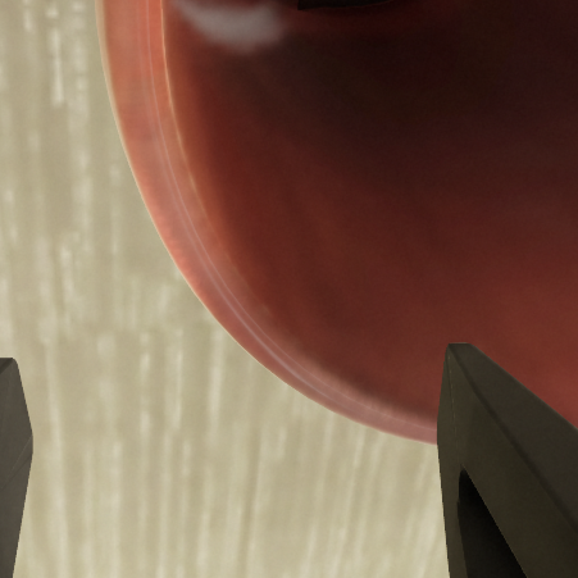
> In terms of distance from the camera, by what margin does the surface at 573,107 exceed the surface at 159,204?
About 20.4 cm further away.
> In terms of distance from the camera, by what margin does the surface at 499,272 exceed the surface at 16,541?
About 25.2 cm further away.
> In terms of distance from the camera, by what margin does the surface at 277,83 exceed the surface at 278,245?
About 11.6 cm further away.
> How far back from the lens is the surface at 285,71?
Estimated at 42.8 cm.
